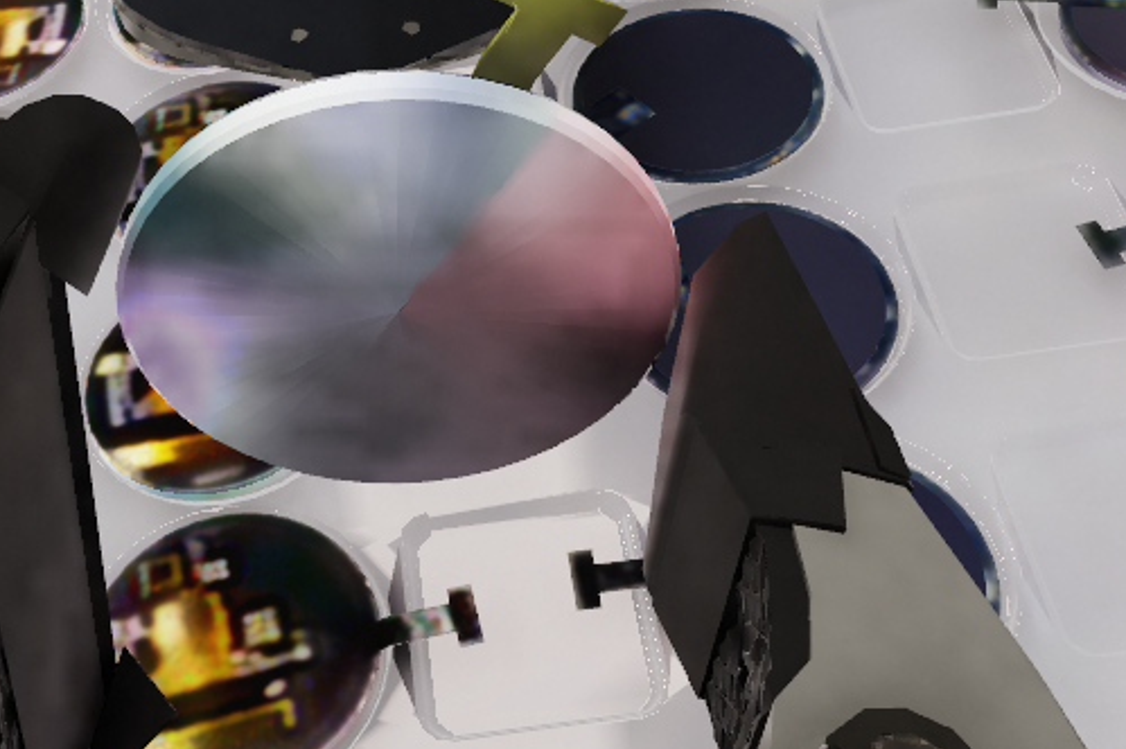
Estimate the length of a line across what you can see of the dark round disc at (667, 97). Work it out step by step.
True span ≈ 4.5 cm
Edge pixels: (573, 97), (825, 97)
Apparent span = 825 − 573 = 252 px
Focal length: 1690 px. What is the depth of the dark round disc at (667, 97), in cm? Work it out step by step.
Depth = focal length × true span ÷ apparent span = 1690 × 4.5 ÷ 252 = 30.2 cm
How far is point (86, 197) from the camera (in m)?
0.105
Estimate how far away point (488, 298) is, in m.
0.136
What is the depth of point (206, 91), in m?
0.334
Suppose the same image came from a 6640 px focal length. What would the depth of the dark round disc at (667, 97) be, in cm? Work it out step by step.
Depth = focal length × true span ÷ apparent span = 6640 × 4.5 ÷ 252 = 118.6 cm
